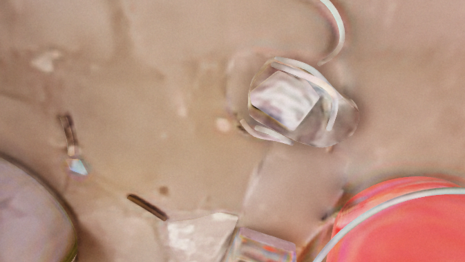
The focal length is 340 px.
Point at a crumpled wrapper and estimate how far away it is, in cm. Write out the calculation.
Location: (209, 246)
Endpoints: (168, 235), (223, 256)
Apparent size = sqrt((223 - 168)^2 + (256 - 235)^2) = 59 px
Physical size: about 5.2 cm
Depth = focal length * physical size / apparent size = 340 * 5.2 / 59 = 30.0 cm
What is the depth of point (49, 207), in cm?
27.5
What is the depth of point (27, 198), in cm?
26.1
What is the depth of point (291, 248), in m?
0.285
